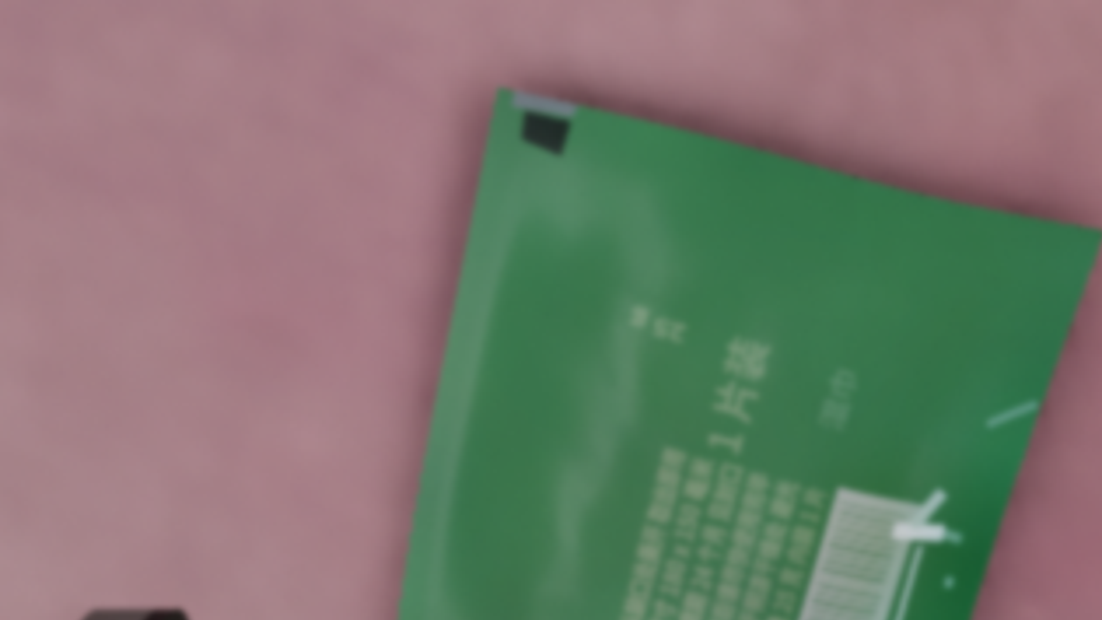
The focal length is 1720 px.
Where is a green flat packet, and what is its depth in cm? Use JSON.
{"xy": [725, 502], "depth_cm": 24.6}
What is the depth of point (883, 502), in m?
0.244
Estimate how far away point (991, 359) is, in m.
0.241
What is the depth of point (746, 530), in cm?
24.7
